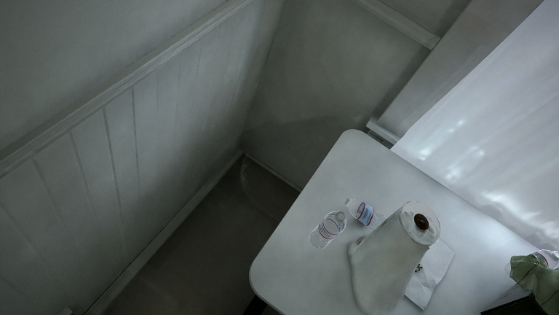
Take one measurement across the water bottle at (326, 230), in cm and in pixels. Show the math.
Actual size ≈ 6.2 cm
Edge pixels: (319, 223), (334, 238)
Size in the image = √((334 - 319)² + (238 - 223)²) = 21 px
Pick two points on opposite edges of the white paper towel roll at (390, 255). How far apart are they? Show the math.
Actual size ≈ 17.9 cm
Edge pixels: (363, 239), (414, 270)
Size in the image = √((414 - 363)² + (270 - 239)²) = 60 px
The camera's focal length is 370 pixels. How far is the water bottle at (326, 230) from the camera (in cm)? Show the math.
Distance from the camera = focal length · actual size / size in the image = 370 · 6.2 / 21 = 109.2 cm
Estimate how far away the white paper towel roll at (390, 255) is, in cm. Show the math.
Distance from the camera = focal length · actual size / size in the image = 370 · 17.9 / 60 = 110.4 cm
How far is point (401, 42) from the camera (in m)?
1.294
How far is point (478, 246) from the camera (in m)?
1.365
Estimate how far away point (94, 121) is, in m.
0.816
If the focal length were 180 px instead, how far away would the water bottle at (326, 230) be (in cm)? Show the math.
Distance from the camera = focal length · actual size / size in the image = 180 · 6.2 / 21 = 53.1 cm
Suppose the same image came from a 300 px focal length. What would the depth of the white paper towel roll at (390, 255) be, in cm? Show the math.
Distance from the camera = focal length · actual size / size in the image = 300 · 17.9 / 60 = 89.5 cm
